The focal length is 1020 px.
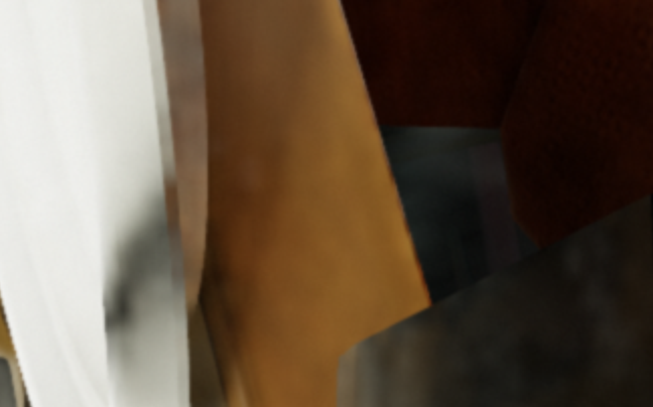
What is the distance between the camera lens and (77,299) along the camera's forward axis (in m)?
0.177

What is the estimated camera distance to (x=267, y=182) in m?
0.123

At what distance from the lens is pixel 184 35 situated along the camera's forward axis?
92mm

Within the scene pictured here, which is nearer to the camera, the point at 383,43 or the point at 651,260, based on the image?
the point at 651,260

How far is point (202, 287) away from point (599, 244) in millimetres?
101

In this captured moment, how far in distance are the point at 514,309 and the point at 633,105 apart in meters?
0.461

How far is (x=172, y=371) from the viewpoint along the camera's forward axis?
0.075 metres

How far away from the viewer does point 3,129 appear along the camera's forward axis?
0.202 m

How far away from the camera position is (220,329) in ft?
0.385

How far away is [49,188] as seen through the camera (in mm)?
192

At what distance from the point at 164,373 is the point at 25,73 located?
13.6 cm

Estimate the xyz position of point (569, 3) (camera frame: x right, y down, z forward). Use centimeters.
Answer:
(11.9, -9.8, 50.2)

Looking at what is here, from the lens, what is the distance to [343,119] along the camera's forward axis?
12.8cm

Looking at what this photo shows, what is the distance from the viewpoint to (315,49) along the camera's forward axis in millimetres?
129

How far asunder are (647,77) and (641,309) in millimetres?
460

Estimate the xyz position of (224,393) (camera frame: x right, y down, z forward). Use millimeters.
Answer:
(-12, 22, 117)

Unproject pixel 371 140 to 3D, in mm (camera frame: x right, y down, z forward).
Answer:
(6, -8, 129)

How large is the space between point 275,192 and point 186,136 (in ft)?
0.095

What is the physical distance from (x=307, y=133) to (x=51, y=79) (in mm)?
74
